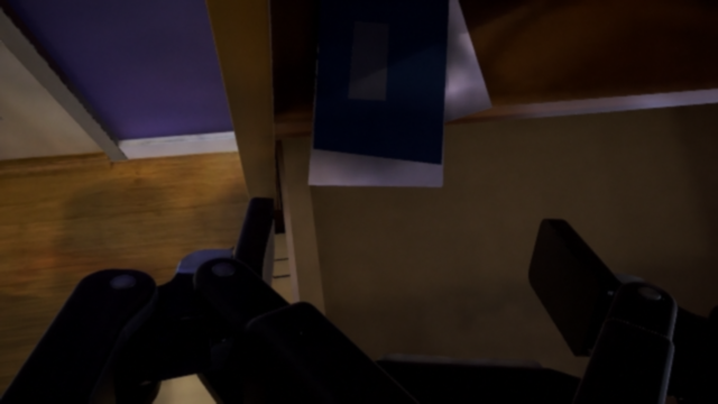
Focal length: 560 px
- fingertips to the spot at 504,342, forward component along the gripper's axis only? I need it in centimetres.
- Approx. 11 cm
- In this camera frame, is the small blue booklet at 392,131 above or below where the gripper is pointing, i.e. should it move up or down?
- Up
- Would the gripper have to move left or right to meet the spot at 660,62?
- Right
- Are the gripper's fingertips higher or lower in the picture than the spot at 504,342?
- Higher
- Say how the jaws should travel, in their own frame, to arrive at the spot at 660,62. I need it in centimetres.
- 13 cm to the right; 3 cm up; 9 cm forward
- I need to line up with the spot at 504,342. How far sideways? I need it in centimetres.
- 8 cm to the right
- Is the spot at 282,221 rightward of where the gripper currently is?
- No
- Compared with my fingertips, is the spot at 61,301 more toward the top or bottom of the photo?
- Bottom
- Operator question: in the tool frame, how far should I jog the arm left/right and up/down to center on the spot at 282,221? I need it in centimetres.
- 5 cm to the left; 8 cm down
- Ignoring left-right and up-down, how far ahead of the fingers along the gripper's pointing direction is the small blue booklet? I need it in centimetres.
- Approx. 6 cm
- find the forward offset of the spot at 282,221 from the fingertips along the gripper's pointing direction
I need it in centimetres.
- Approx. 16 cm
